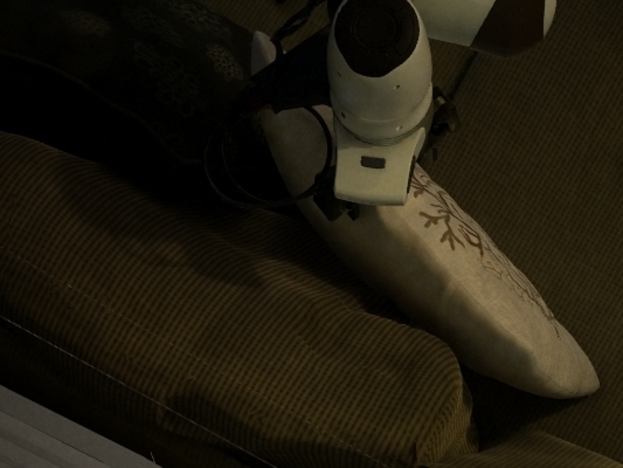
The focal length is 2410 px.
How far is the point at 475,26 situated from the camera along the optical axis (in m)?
2.00

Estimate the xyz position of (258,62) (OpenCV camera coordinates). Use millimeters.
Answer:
(-50, -162, 2288)

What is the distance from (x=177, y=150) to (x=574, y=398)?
0.55 metres

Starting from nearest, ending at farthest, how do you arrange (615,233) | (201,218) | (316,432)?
1. (316,432)
2. (201,218)
3. (615,233)

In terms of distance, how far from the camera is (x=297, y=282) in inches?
89.51

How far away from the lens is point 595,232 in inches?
103.68

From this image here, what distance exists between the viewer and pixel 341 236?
2.31m

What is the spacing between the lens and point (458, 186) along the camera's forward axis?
2650 mm

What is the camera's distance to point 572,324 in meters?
2.60

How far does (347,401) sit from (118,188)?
31.3cm

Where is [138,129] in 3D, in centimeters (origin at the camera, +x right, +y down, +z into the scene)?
(-16.5, -10.0, 230.3)

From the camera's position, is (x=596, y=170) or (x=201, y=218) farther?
(x=596, y=170)

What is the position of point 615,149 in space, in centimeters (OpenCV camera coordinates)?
(33.6, -9.4, 266.4)

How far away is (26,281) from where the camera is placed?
2.20m

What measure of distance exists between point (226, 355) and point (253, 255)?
16.3 centimetres

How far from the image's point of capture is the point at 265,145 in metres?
2.52

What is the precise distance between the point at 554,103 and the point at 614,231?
0.517 feet

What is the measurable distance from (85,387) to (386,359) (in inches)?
11.07

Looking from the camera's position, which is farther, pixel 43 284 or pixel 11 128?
pixel 11 128

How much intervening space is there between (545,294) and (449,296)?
16.73 inches

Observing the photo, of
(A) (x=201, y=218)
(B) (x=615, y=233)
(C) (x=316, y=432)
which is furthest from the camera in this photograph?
(B) (x=615, y=233)

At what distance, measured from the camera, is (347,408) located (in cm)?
214.8
